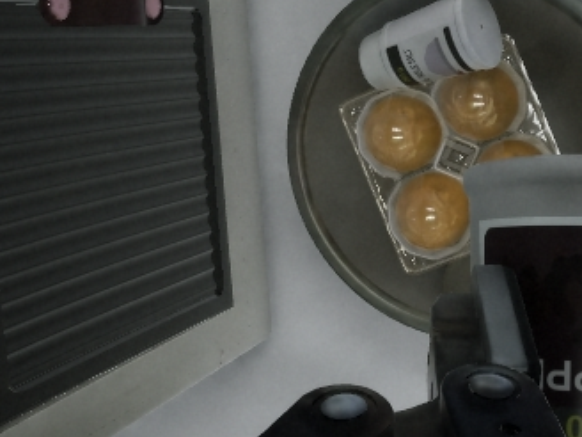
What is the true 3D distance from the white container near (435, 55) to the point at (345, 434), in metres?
Close to 0.406 m.
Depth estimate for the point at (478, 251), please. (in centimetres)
About 16.6 cm.
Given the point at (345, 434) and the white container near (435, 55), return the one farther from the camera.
The white container near (435, 55) is more distant.
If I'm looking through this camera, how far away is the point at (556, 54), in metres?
Around 0.542 m.
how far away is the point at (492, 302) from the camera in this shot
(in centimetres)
The point at (492, 302) sits about 14.5 cm away.
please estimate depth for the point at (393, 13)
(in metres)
The point at (393, 13) sits about 0.532 m away.
